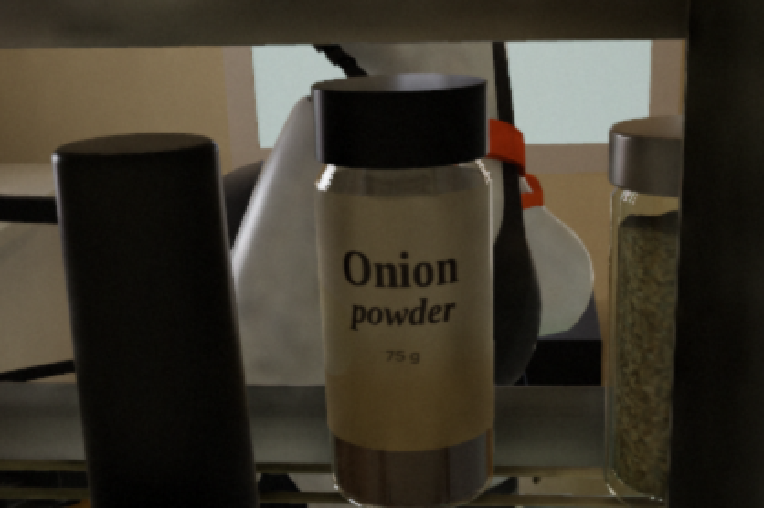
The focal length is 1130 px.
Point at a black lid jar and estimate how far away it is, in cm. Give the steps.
Pixel: (410, 273)
Endpoints: (323, 340), (493, 334)
Size in the image = √((493 − 323)² + (340 − 334)²) = 170 px
Physical size ≈ 4.2 cm
Depth = focal length × physical size / size in the image = 1130 × 4.2 / 170 = 27.9 cm
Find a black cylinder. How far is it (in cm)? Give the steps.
Pixel: (154, 468)
Endpoints: (82, 442), (250, 423)
Size in the image = √((250 − 82)² + (442 − 423)²) = 169 px
Physical size ≈ 3.8 cm
Depth = focal length × physical size / size in the image = 1130 × 3.8 / 169 = 25.4 cm
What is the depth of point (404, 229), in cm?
25.5
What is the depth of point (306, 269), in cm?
45.8
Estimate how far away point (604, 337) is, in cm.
200.6
